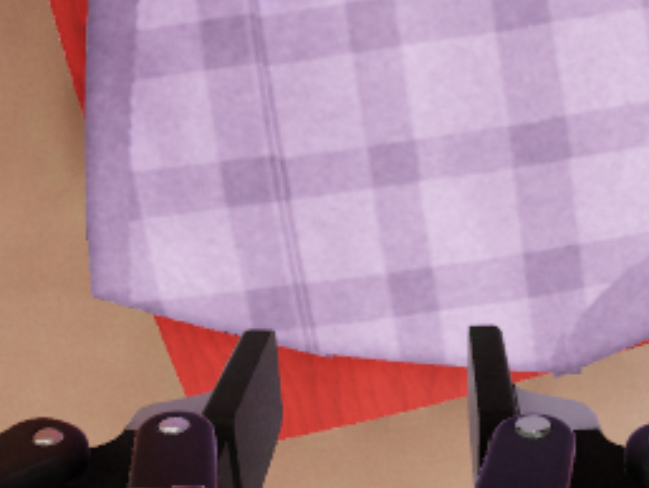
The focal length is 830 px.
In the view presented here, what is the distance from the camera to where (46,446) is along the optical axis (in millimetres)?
115

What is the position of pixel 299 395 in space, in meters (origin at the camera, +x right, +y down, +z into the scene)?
(-0.008, 0.048, 0.259)

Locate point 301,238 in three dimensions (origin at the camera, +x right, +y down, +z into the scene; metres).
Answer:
(-0.007, -0.001, 0.239)

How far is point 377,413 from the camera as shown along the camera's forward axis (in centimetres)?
25.8

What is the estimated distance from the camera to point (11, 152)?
0.33 m

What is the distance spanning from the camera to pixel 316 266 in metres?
0.24

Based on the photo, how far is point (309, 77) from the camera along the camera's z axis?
225 millimetres

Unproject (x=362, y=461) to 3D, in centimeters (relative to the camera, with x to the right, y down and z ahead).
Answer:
(1.5, 9.4, 35.0)

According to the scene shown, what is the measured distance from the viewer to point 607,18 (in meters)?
0.21

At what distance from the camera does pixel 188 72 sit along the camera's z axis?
22.8 centimetres

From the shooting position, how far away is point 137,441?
117 millimetres

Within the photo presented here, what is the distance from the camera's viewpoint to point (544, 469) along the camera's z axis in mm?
104
